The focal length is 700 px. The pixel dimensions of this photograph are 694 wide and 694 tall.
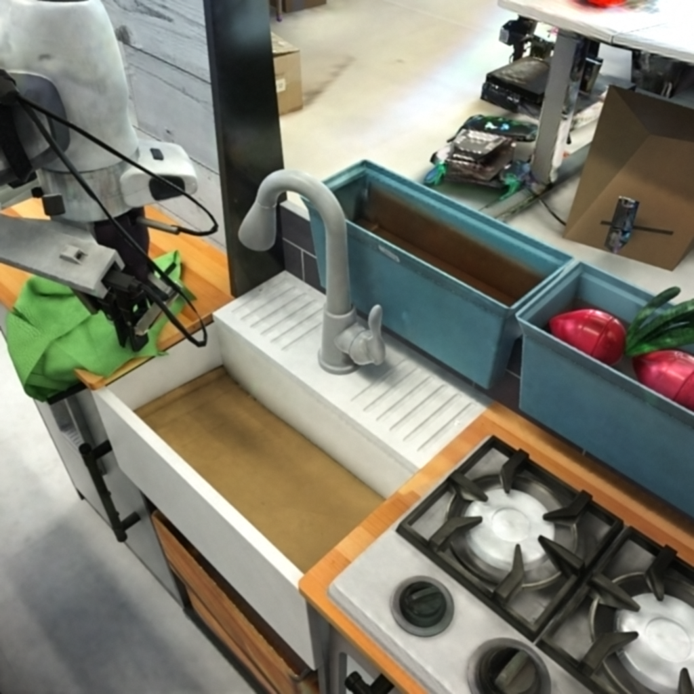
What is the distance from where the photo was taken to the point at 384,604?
0.55 m

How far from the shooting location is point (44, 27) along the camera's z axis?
491 millimetres

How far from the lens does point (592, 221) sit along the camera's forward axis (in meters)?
1.91

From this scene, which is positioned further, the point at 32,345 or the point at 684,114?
the point at 684,114

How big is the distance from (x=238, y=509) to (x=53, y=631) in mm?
620

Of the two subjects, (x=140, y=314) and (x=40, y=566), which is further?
(x=40, y=566)

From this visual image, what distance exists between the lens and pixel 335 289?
2.248 feet

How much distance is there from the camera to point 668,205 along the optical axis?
1.85m

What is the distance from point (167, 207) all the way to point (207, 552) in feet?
1.57

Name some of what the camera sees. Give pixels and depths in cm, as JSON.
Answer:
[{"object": "tap lever", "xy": [373, 348], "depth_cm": 69.2}, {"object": "toy faucet", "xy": [261, 228], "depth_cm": 68.5}, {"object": "stove knob", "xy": [423, 613], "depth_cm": 52.6}, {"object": "toy radish", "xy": [586, 335], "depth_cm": 56.3}]

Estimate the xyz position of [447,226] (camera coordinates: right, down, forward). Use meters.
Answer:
(0.102, -0.122, 0.704)

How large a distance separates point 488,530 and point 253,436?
32.6 cm

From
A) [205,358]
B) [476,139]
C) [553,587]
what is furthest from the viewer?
[476,139]

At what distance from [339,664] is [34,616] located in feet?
2.33

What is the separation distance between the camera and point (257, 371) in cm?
82.0

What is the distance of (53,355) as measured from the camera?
77.3 cm

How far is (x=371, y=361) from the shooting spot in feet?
2.32

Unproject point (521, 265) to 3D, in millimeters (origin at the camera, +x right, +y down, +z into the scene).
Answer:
(165, -77, 660)
